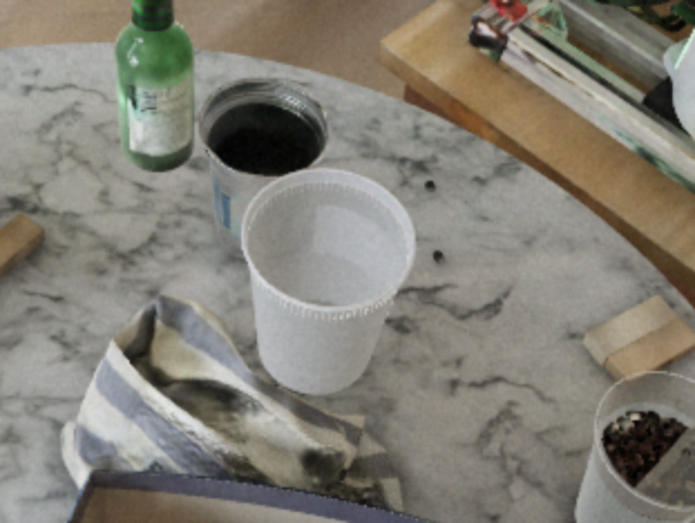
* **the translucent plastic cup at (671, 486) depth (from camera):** 0.76 metres
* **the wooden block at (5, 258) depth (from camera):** 0.94 metres
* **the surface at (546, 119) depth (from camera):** 1.13 metres
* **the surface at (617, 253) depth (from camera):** 1.02 metres
